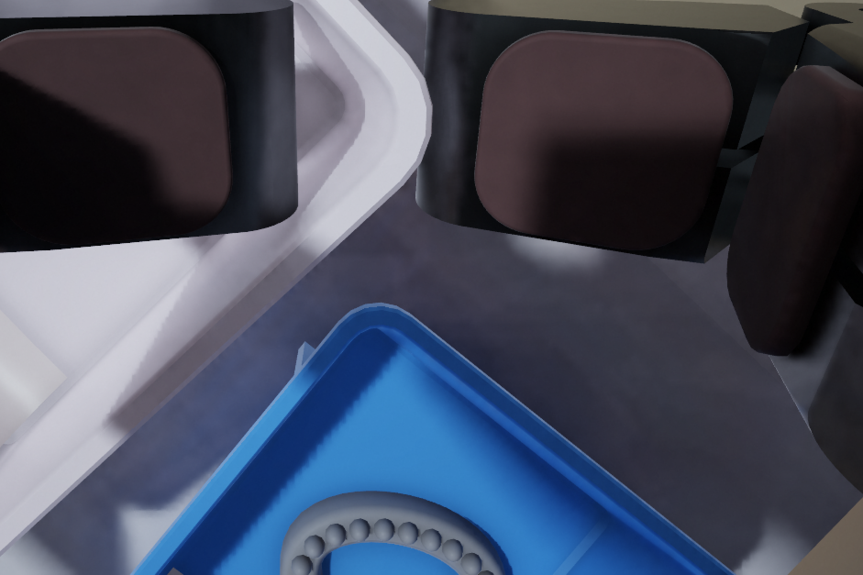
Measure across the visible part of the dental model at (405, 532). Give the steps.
Actual span ≈ 7.1 cm
Edge pixels: (287, 532), (482, 532)
Apparent span = 482 − 287 = 195 px
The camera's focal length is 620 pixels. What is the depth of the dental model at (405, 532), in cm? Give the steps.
Depth = focal length × actual span / apparent span = 620 × 7.1 / 195 = 22.6 cm
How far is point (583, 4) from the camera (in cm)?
9.7
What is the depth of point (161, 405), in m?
0.103
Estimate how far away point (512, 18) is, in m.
0.085
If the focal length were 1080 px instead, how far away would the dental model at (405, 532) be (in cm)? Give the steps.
Depth = focal length × actual span / apparent span = 1080 × 7.1 / 195 = 39.3 cm
